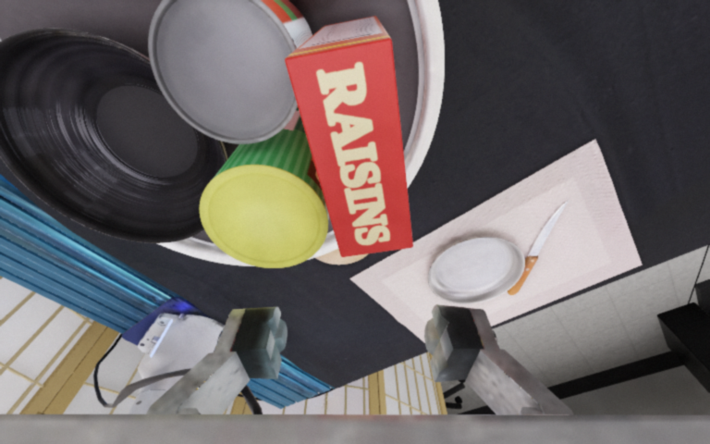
1. Which lies at a shorter distance from the camera: the knife at <532, 259> or the surface at <226, 375>? Reply in plain English.
It's the surface at <226, 375>.
2. depth from camera for the surface at <631, 106>
Reply in plain English.
The camera is 38.6 centimeters from the surface at <631, 106>.
3. Distance, the silver metal plate at <464, 284> to the knife at <532, 259>? Reply in plain English.
12.4 centimeters
4. How far does the camera sit from the silver metal plate at <464, 284>? Reply in plain English.
Its depth is about 57.7 centimeters.
